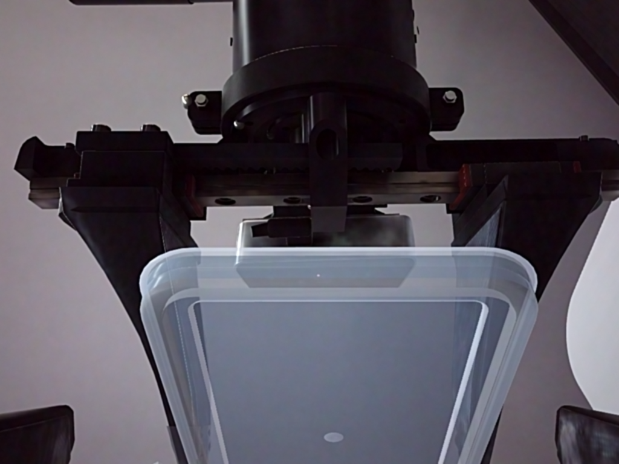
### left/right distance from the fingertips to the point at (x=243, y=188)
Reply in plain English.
0.8 inches to the left.

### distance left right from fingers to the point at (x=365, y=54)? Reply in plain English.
That's 0.5 inches to the right.

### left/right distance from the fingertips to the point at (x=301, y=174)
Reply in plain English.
Probably 0.1 inches to the left.

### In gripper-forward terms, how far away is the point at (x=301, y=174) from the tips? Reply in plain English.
Roughly 2.8 inches ahead of the tips.

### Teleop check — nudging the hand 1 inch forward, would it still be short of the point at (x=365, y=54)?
yes

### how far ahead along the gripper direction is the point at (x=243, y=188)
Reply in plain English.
Estimated 2.8 inches.

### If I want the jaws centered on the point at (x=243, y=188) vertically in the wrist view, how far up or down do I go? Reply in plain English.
Shift 1.5 inches up to line up.

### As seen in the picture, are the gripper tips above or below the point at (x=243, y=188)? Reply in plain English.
In the picture, the gripper tips are below the point at (x=243, y=188).

